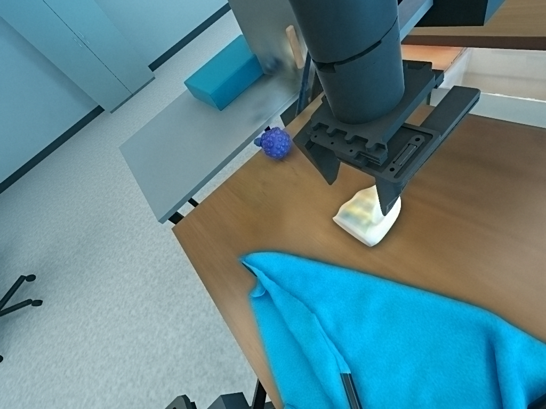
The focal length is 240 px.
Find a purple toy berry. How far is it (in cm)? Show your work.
Location: (281, 141)
Edges: (264, 132), (286, 153)
Size in pixels = √((286 - 264)² + (153 - 132)²) = 30 px
Physical size ≈ 5.3 cm
Depth = focal length · physical size / size in pixels = 240 · 5.3 / 30 = 42.4 cm
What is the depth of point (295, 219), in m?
0.36
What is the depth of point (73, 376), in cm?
128.1
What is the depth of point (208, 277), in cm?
36.3
